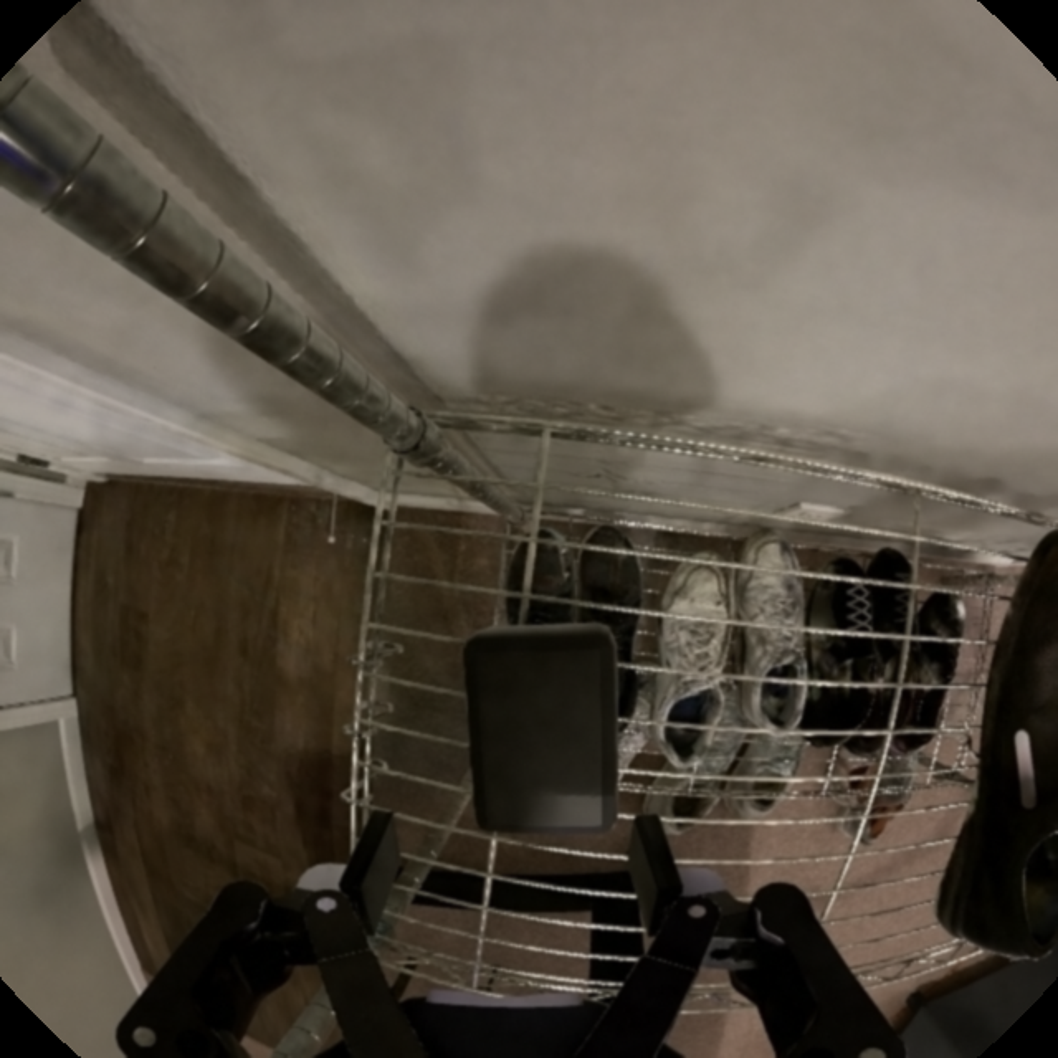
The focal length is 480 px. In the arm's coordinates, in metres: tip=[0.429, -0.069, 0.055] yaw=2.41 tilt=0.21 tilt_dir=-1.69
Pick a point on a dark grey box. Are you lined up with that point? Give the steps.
Dark grey box: pixel (548, 676)
Spot straight below the gripper: (536, 750)
Offset right in the image ≈ 0.005 m
Offset up in the image ≈ 0.036 m
Image right, in the arm's axes = (cos(yaw), sin(yaw)) = (cos(2.41), sin(2.41)) = (-0.744, 0.668)
Image up, in the arm's axes = (-sin(yaw), cos(yaw)) = (-0.668, -0.744)
Move = offset right × image right + offset up × image up = 0.005 × (-0.744, 0.668) + 0.036 × (-0.668, -0.744) = (-0.028, -0.023) m
New position = tip + move = (0.429, -0.069) + (-0.028, -0.023) = (0.401, -0.092) m
Length of the move = √((-0.028)² + (-0.023)²) = 0.036 m
Lined up (within 0.02 m)? 0.036 ≥ 0.02, so no
